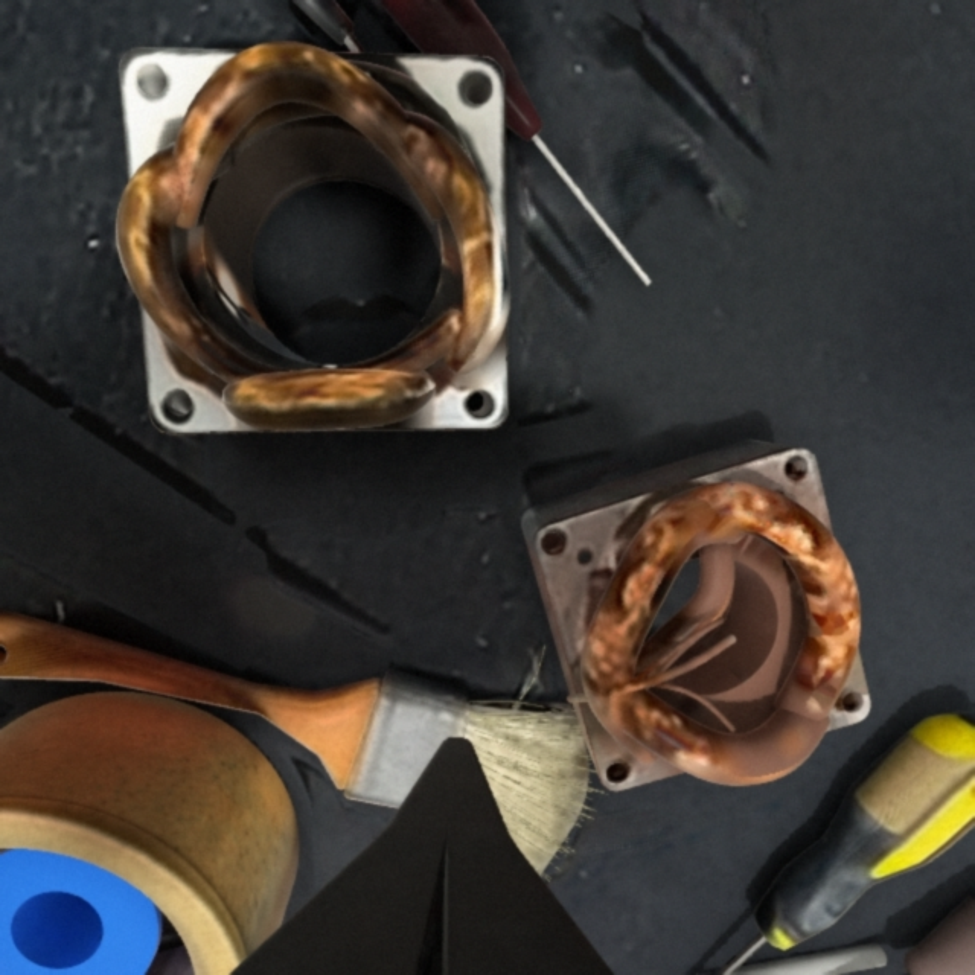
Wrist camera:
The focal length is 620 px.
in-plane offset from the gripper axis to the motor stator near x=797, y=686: Right 8.3 cm and down 1.6 cm
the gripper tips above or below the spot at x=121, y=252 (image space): Below
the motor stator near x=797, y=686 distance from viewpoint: 15.7 cm
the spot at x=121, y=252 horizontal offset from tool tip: Left 6.6 cm
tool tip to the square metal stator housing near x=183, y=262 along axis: 5.3 cm
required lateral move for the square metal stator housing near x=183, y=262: Left
